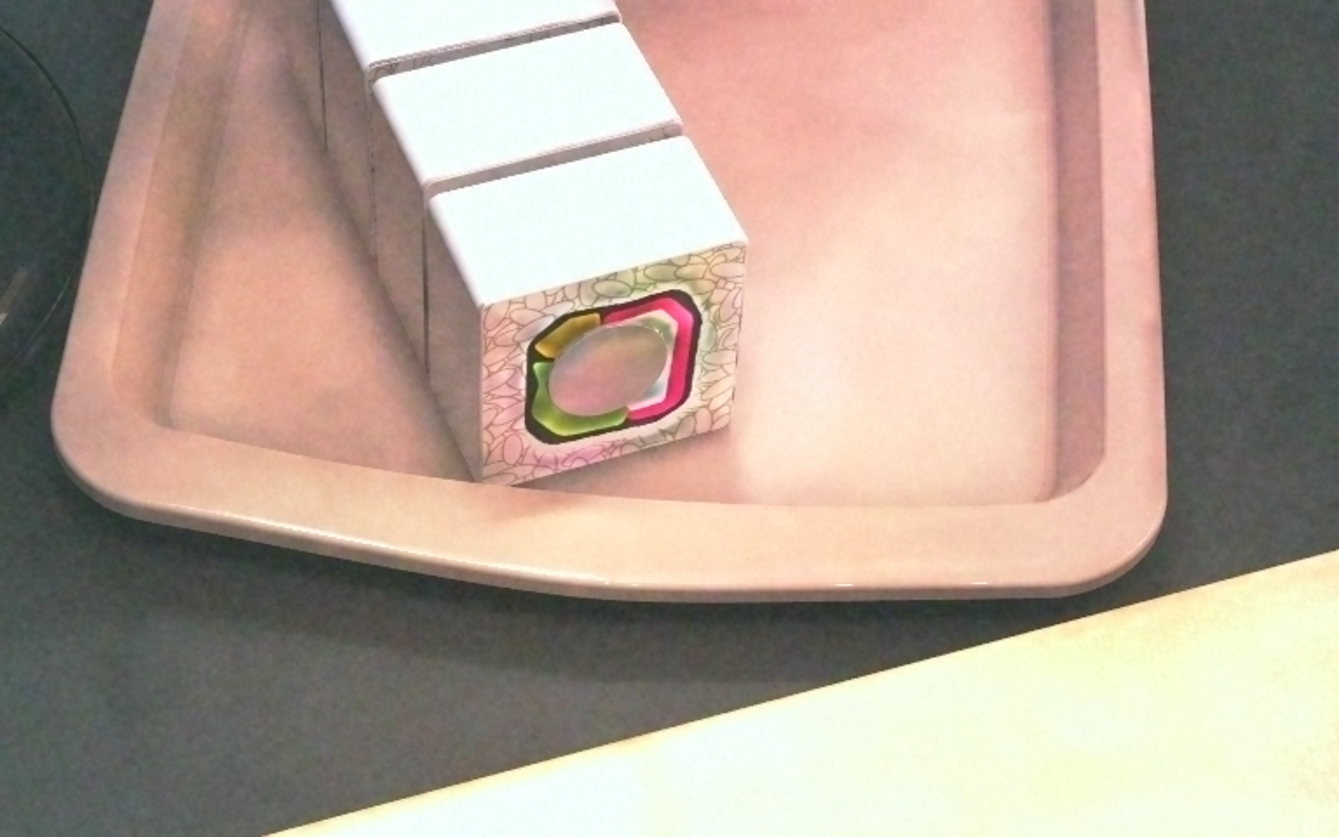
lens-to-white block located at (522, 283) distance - 369 millimeters
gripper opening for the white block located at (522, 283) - 45 millimeters
